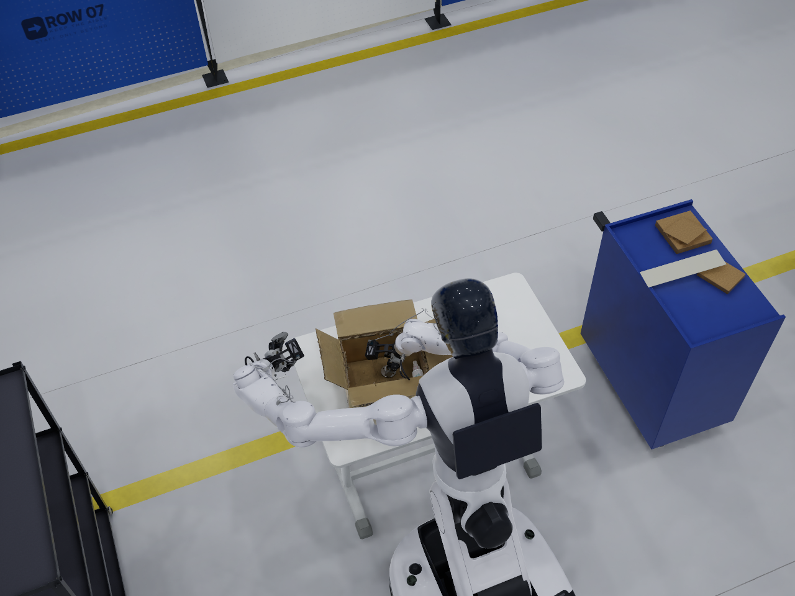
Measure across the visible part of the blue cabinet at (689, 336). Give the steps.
Real size ≈ 97.5 cm
Edges: (618, 220), (736, 413)
Apparent size = √((736 − 618)² + (413 − 220)²) = 226 px
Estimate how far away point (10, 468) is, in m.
2.818
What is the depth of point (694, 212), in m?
3.811
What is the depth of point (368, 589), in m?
3.679
